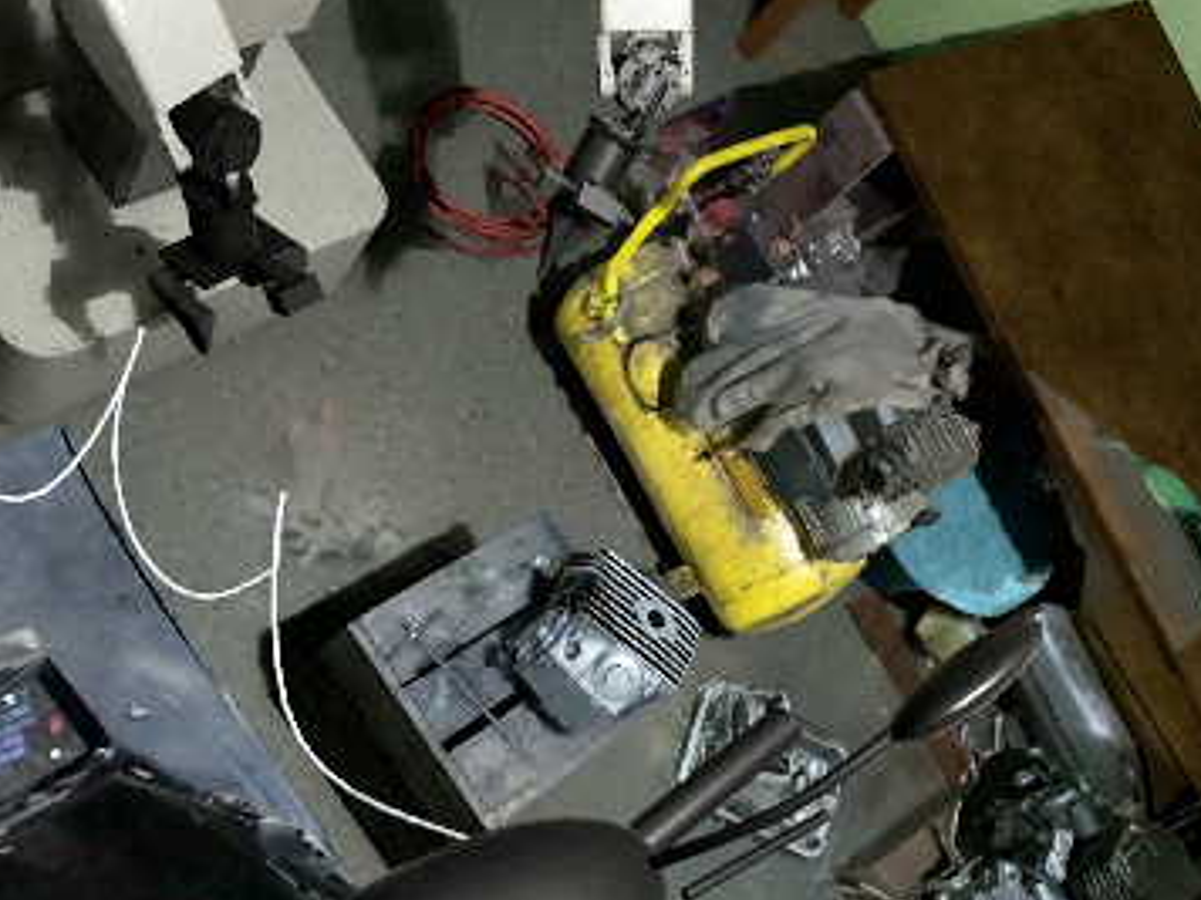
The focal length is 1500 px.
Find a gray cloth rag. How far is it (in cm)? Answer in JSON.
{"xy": [888, 365], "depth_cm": 177.6}
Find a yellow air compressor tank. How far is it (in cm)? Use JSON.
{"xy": [797, 524], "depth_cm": 201.9}
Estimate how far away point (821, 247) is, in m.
2.246
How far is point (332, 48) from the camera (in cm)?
214.0
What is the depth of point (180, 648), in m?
1.485
